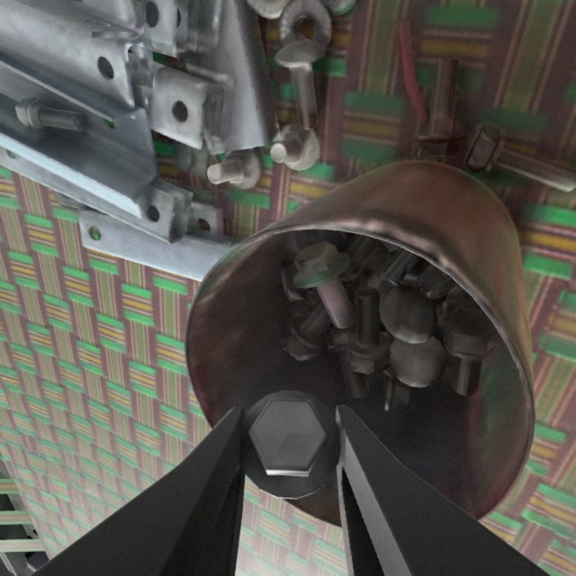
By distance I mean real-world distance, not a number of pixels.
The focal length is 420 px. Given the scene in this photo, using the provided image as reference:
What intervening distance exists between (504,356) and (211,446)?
0.468ft

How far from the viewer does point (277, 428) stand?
9.4 centimetres

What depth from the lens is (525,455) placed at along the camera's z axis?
106 millimetres

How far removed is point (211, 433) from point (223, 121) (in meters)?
0.187

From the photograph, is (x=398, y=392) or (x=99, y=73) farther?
(x=99, y=73)

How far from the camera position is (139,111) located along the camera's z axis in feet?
0.739

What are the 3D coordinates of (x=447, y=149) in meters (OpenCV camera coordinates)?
(0.073, -0.063, 0.192)

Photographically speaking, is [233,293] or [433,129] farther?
[433,129]

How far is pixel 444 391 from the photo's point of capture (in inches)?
7.99

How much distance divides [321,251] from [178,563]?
0.403ft

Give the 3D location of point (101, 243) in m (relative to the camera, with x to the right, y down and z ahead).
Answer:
(-0.137, -0.033, 0.308)

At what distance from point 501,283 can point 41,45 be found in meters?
0.251

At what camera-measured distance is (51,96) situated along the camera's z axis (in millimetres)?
262

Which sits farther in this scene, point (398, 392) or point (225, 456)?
point (398, 392)

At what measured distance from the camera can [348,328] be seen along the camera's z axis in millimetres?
198

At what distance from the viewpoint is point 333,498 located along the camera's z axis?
159mm

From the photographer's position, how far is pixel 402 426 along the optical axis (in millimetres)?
191
